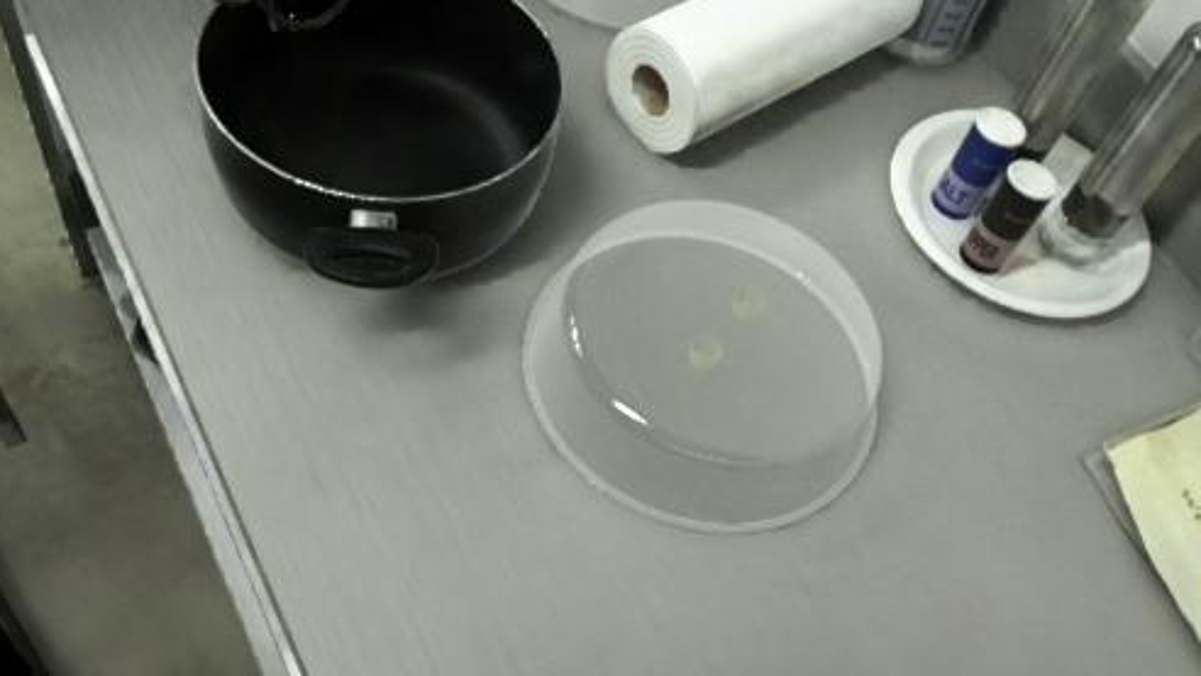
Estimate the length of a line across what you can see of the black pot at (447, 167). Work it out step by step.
True size ≈ 25.9 cm
Edge pixels: (239, 214), (519, 2)
Size in pixels = √((519 - 239)² + (214 - 2)²) = 351 px
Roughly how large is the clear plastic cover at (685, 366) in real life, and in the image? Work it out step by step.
True size ≈ 24.4 cm
Edge pixels: (522, 366), (881, 366)
Size in pixels = 881 - 522 = 359 px
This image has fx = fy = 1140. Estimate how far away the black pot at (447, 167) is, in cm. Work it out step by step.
Depth = focal length · true size / size in pixels = 1140 · 25.9 / 351 = 84.1 cm
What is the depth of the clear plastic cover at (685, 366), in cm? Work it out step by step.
Depth = focal length · true size / size in pixels = 1140 · 24.4 / 359 = 77.5 cm
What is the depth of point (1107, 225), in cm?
91.2
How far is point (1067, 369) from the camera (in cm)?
89.0
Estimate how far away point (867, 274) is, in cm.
90.3
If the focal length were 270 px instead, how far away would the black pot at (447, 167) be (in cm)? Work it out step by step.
Depth = focal length · true size / size in pixels = 270 · 25.9 / 351 = 19.9 cm
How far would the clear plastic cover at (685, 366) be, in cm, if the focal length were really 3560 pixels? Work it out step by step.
Depth = focal length · true size / size in pixels = 3560 · 24.4 / 359 = 242.0 cm
